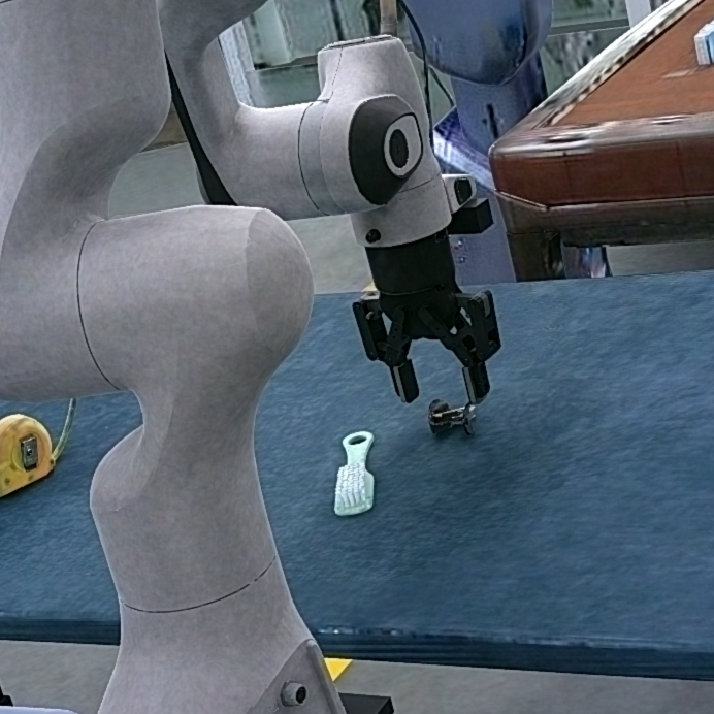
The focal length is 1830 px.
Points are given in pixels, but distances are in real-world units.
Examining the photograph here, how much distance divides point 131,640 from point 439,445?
1.766 ft

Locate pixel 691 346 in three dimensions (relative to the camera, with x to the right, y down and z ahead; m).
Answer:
(0.323, -0.010, 1.763)

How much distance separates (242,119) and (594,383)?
44.4 centimetres

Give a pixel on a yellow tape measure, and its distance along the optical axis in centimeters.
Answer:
(28, 455), 182.6 centimeters

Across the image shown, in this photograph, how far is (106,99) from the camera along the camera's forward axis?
43.49 inches

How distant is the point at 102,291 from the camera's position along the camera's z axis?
3.637 feet

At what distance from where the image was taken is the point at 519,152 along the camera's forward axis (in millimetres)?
2547

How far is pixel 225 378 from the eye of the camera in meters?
1.118

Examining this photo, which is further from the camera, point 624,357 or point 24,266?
point 624,357

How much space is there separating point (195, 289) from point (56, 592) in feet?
1.897

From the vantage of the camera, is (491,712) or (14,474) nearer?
(14,474)

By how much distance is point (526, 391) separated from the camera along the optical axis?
1756mm

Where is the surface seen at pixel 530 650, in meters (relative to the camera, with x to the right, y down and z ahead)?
(0.127, 0.214, 1.337)

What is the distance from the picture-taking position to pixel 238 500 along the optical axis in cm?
117.7

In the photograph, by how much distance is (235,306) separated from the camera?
3.579 ft

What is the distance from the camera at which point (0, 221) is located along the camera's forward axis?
1125 millimetres

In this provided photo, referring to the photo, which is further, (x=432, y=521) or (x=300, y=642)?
(x=432, y=521)

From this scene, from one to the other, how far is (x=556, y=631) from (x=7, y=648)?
2.057 m
